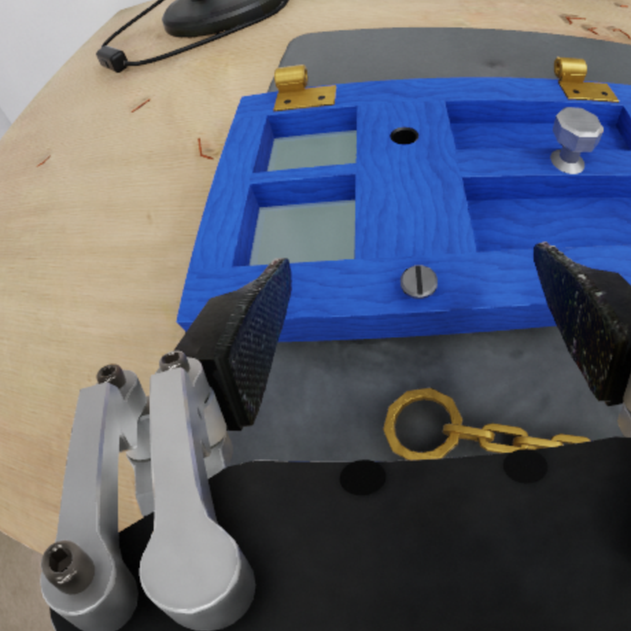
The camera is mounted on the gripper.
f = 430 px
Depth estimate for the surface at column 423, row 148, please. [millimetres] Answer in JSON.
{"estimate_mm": 196}
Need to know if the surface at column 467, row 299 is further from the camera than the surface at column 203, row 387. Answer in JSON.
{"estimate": true}
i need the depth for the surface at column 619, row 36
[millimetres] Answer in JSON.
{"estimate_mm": 278}
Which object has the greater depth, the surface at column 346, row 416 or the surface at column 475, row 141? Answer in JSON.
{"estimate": "surface at column 475, row 141"}
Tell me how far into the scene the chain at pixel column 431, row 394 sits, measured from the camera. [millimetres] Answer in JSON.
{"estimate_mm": 164}
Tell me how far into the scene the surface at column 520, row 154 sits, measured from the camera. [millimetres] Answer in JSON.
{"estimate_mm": 184}
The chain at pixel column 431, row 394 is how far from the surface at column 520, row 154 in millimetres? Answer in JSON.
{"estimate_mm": 125}
